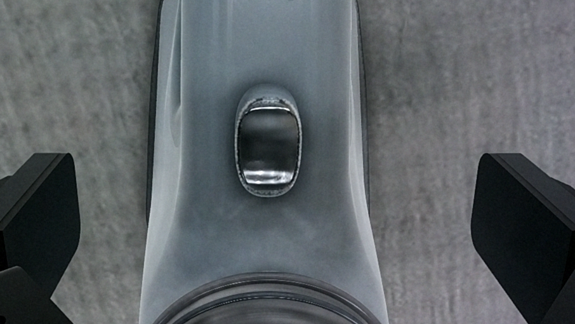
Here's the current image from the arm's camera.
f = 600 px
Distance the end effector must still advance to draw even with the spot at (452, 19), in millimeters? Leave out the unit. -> 69
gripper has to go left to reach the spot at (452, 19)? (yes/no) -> No
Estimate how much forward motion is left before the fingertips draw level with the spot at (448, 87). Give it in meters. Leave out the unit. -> 0.068
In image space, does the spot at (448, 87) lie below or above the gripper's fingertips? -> Above
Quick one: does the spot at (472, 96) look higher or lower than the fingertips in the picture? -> Higher
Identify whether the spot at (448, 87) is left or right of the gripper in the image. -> right
